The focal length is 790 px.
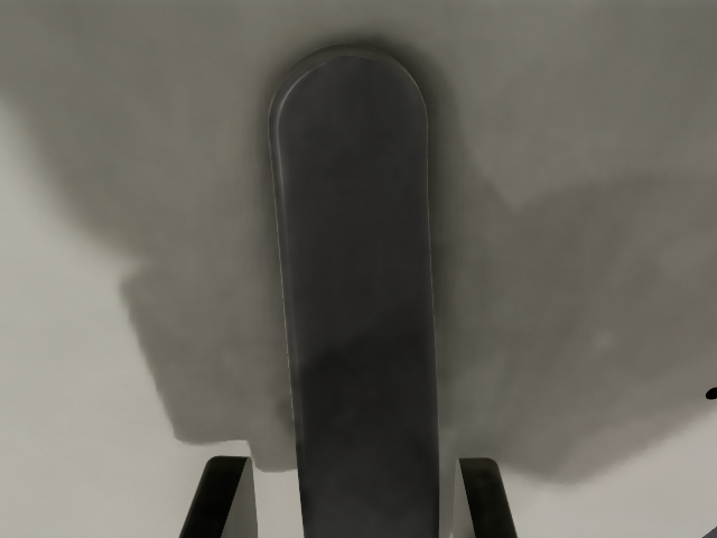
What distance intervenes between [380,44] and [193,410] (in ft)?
0.25

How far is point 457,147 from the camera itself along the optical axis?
0.383 ft

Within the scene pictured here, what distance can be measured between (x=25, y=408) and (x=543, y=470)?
10.4cm

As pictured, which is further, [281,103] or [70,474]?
[70,474]

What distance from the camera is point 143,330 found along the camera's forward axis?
0.437ft

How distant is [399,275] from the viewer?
0.11 metres

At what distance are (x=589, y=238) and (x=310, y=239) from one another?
0.05 metres

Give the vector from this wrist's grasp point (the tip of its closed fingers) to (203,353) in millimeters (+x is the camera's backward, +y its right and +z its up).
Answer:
(6, -26, 26)

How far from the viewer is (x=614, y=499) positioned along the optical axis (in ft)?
0.59

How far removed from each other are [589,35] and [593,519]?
0.12 meters

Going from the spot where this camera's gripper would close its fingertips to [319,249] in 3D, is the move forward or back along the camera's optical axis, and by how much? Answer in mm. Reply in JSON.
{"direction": "back", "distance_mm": 31}

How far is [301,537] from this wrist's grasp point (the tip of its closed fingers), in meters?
0.04

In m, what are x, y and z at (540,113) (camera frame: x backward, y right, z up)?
(-0.115, 0.027, 0.023)

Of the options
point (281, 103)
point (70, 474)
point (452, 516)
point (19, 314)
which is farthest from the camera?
point (452, 516)

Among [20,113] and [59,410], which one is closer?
[20,113]

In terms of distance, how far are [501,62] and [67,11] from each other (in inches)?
2.24

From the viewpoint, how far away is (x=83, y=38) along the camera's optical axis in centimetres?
10.2

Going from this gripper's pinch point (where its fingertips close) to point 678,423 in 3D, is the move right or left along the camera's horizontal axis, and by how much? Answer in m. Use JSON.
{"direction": "right", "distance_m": 0.067}

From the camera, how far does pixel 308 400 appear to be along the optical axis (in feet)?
0.38

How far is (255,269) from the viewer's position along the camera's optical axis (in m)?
0.13

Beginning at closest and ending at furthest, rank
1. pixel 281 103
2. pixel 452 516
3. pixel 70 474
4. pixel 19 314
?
pixel 281 103 < pixel 19 314 < pixel 70 474 < pixel 452 516

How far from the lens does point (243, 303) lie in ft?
0.43

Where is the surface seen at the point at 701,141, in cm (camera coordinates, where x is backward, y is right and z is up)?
(-12.1, 5.3, 2.0)

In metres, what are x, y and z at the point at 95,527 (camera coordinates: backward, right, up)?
(-0.166, -0.055, -0.054)

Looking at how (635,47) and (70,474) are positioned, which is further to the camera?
(70,474)

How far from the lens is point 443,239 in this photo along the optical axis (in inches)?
5.00

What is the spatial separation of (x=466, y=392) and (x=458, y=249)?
0.04 metres
